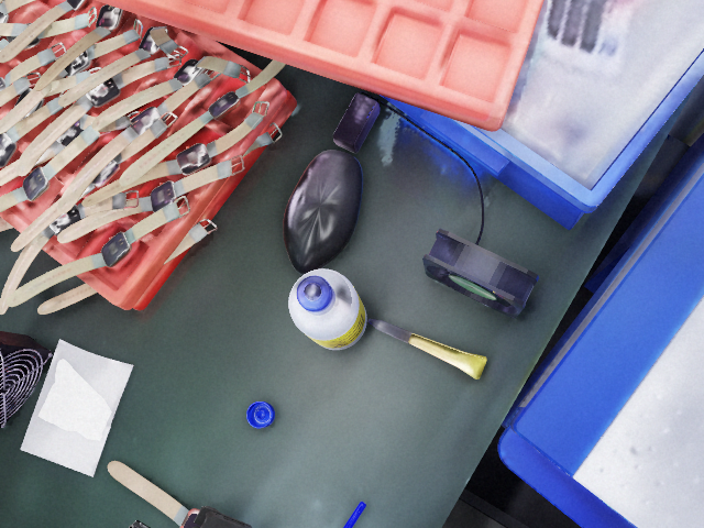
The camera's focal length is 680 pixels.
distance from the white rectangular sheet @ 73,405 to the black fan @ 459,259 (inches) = 21
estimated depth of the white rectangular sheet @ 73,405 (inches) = 36
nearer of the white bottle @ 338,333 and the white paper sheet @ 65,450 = white bottle
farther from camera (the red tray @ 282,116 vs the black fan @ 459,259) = red tray
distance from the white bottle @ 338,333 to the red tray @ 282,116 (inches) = 13
